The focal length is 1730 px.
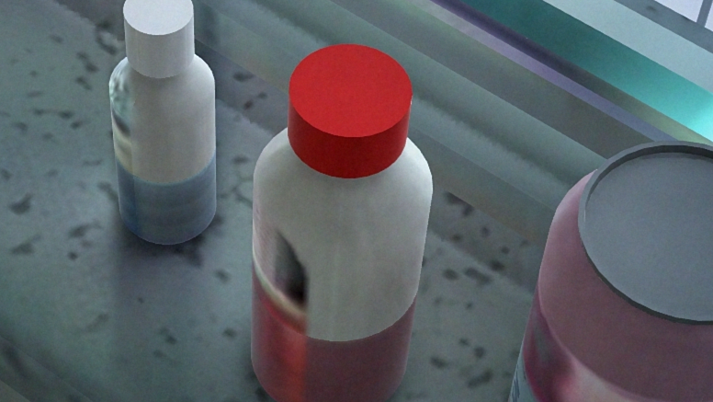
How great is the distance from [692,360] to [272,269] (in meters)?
0.115

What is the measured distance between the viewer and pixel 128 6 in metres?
0.483

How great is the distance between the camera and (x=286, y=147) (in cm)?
45.0

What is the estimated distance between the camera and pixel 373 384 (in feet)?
1.638

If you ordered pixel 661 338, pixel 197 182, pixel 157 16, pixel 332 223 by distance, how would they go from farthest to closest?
pixel 197 182 → pixel 157 16 → pixel 332 223 → pixel 661 338

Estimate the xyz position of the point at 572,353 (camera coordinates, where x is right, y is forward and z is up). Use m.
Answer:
(0.054, 0.433, -0.038)

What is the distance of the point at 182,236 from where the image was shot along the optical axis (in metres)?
0.544

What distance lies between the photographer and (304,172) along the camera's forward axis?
0.441 m

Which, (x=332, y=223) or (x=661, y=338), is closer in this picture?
(x=661, y=338)

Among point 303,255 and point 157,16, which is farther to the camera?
point 157,16

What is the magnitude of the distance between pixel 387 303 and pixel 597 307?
7.1 cm

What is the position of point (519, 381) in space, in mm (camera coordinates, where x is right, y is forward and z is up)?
(45, 477, -50)

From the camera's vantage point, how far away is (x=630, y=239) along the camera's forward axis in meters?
0.424

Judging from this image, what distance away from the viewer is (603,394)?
434 millimetres

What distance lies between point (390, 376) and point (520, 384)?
4.5cm

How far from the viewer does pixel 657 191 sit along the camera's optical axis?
0.434 metres

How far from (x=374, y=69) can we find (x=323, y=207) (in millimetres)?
37
